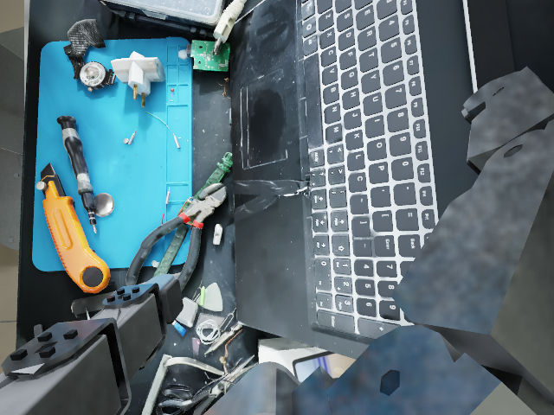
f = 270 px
The green circuit board at <200, 60> lies at roughly 338 mm from the camera.
The range from the camera to pixel <132, 175> is 341 mm.
The black wristwatch at <79, 40> is at a depth of 351 mm.
The scissors at <235, 375> have a depth from the camera of 316 mm.
Taking depth into account, pixel <176, 365> and the scissors at <235, 375> are 71 mm apart.
The z-distance from the camera to the orange utility knife at <91, 270> is 312 mm.
In camera coordinates, pixel <296, 79> has a depth of 276 mm.
The scene depth at pixel <188, 94> is 348 mm.
